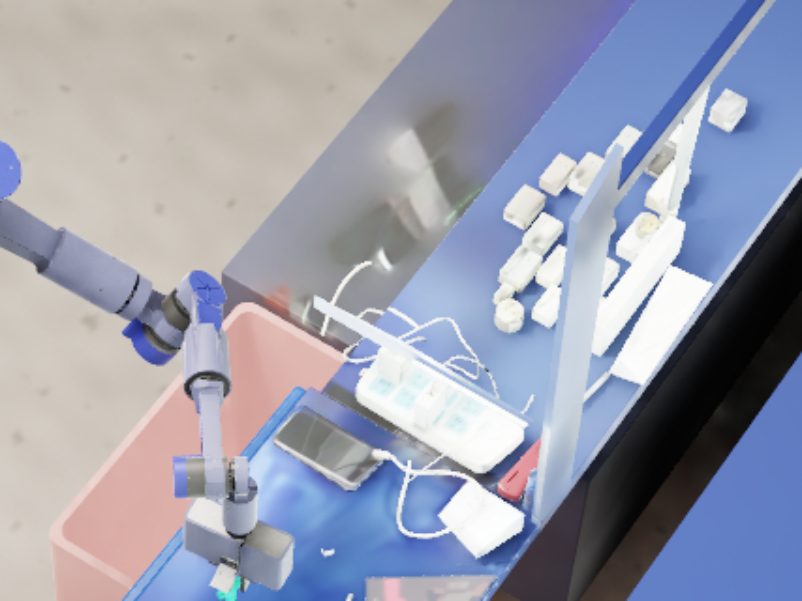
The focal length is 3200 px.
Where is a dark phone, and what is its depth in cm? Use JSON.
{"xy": [308, 442], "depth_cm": 466.6}
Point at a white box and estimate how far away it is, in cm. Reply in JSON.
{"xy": [502, 524], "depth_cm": 459.0}
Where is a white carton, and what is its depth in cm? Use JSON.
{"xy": [645, 337], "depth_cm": 474.2}
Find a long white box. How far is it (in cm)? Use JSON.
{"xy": [637, 280], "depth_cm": 479.1}
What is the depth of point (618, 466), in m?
5.169
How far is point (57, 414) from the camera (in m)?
5.551
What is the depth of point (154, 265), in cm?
573.4
